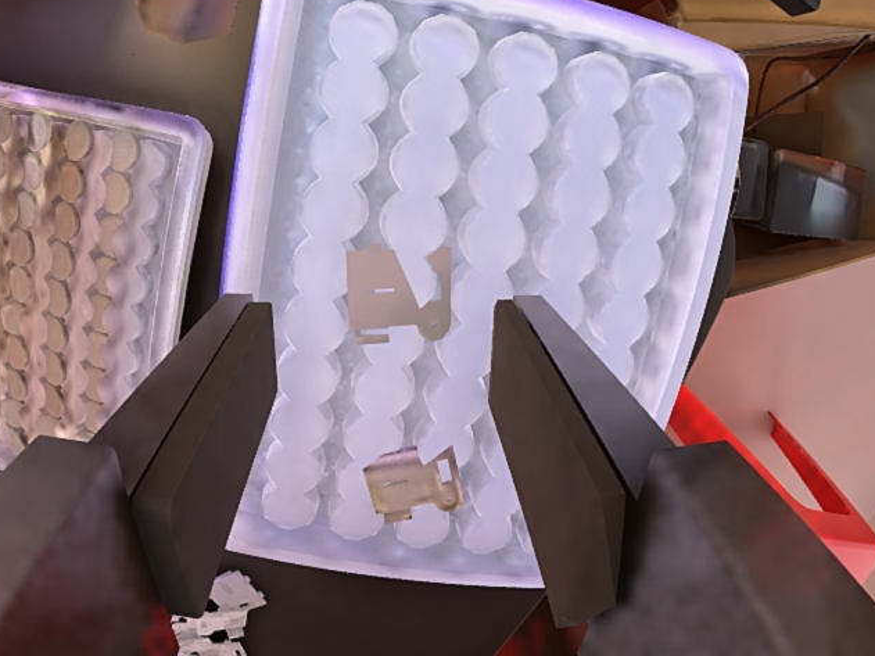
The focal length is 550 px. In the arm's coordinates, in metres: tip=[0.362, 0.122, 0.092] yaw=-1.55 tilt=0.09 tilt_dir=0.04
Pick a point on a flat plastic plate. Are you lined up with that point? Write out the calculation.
Flat plastic plate: at (365, 305)
Spot straight below the gripper: (382, 296)
Offset right in the picture ≈ -0.004 m
Offset up in the picture ≈ -0.002 m
Picture right, in the arm's axes = (cos(yaw), sin(yaw)) = (cos(-1.55), sin(-1.55)) = (0.021, -1.000)
Picture up, in the arm's axes = (-sin(yaw), cos(yaw)) = (1.000, 0.021)
Move = offset right · picture right + offset up · picture up = -0.004 · (0.021, -1.000) + (-0.002) · (1.000, 0.021) = (-0.002, 0.004) m
New position = tip + move = (0.362, 0.122) + (-0.002, 0.004) = (0.360, 0.126) m
Distance to move = √((-0.002)² + 0.004²) = 0.004 m
Lined up (within 0.02 m)? 0.004 < 0.02, so yes
